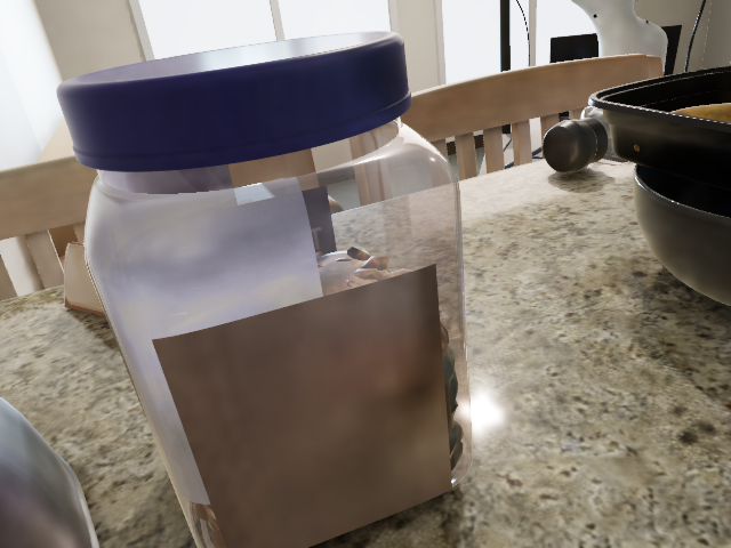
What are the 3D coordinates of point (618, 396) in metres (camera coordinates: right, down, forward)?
(0.122, 0.059, 0.264)

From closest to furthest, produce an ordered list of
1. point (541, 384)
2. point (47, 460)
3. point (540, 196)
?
point (47, 460)
point (541, 384)
point (540, 196)

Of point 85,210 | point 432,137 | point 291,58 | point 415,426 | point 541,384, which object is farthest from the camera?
point 432,137

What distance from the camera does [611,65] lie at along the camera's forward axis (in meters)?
0.752

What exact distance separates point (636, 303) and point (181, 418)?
0.280 m

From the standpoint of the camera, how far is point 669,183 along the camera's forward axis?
1.274ft

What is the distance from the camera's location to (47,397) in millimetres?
322

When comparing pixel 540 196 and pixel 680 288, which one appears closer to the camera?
pixel 680 288

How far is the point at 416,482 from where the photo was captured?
0.208m

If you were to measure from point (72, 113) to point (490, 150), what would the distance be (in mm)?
661

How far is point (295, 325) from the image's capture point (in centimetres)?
16.3

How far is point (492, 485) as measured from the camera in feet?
0.742

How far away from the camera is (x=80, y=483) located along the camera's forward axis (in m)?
0.257

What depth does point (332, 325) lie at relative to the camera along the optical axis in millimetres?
168

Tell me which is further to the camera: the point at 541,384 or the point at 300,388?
the point at 541,384

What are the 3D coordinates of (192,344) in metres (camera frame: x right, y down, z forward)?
(-0.049, 0.020, 0.155)

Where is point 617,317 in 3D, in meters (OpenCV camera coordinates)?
(0.149, 0.026, 0.322)

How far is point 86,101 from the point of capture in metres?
0.145

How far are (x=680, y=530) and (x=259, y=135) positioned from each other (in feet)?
0.657

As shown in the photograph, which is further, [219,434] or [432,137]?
[432,137]

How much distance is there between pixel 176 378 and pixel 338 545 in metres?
0.101

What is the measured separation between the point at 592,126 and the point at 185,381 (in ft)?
1.646

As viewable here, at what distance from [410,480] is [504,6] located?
60.27 inches
